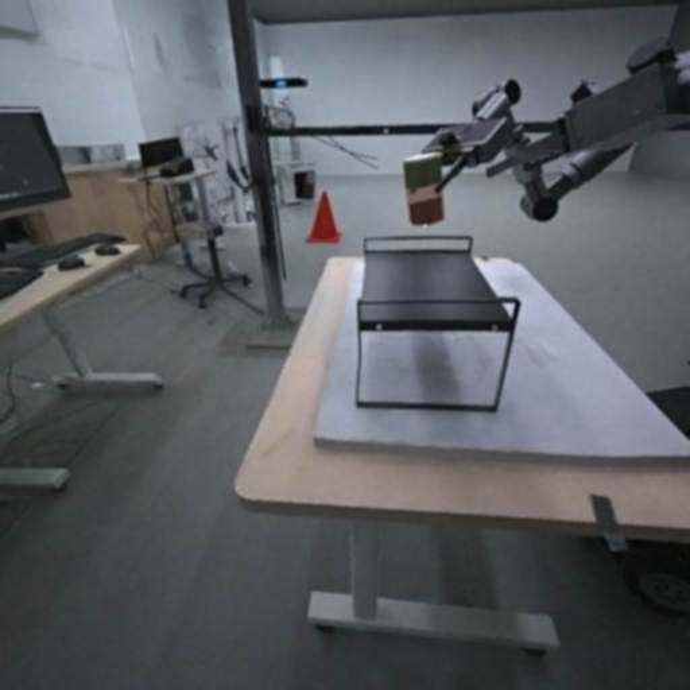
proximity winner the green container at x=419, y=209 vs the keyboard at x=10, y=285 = green container
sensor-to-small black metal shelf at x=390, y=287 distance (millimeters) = 629
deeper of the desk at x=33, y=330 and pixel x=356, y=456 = desk at x=33, y=330
